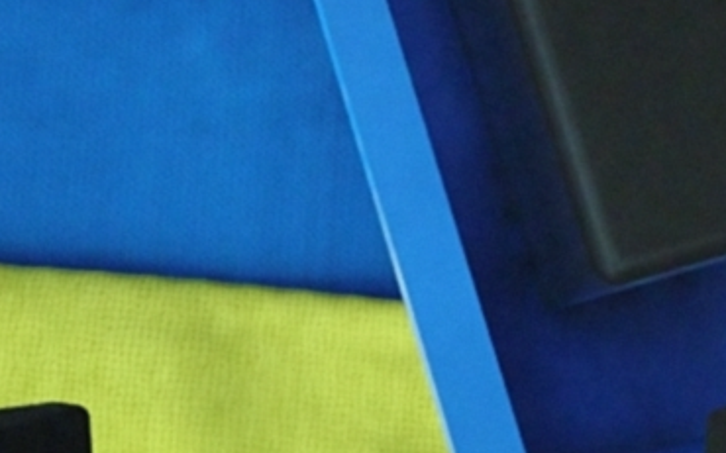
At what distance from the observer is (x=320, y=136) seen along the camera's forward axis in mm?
327

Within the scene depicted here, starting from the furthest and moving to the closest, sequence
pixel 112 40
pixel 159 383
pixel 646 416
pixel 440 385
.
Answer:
pixel 112 40
pixel 159 383
pixel 646 416
pixel 440 385

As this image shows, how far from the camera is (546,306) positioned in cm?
25.4

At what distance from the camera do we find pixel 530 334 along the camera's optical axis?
0.830ft

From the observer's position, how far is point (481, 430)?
0.602 ft

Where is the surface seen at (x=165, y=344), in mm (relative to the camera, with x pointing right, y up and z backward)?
(-44, -26, -308)

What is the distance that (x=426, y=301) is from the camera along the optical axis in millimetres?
185

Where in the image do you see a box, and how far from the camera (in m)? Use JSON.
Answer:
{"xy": [628, 140], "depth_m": 0.194}

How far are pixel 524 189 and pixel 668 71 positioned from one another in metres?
0.043

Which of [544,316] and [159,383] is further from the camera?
[159,383]

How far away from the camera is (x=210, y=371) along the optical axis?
12.14 inches

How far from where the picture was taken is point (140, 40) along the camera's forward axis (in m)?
0.329

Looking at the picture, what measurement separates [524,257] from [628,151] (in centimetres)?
6.3

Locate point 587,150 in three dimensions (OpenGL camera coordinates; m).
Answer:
(0.032, 0.011, -0.194)

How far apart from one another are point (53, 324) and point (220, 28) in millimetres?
81

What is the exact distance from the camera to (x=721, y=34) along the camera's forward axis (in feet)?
0.644

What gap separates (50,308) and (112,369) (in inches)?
0.79

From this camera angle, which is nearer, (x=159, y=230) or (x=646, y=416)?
(x=646, y=416)
